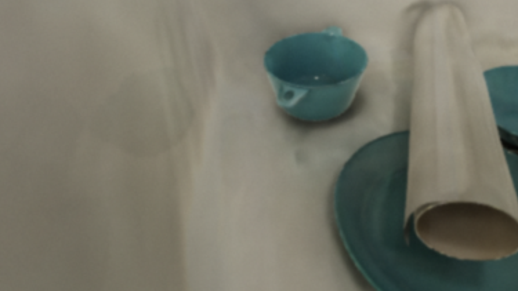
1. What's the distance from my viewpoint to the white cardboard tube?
0.126 m
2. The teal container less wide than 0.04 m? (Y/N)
N
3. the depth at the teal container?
0.323 m
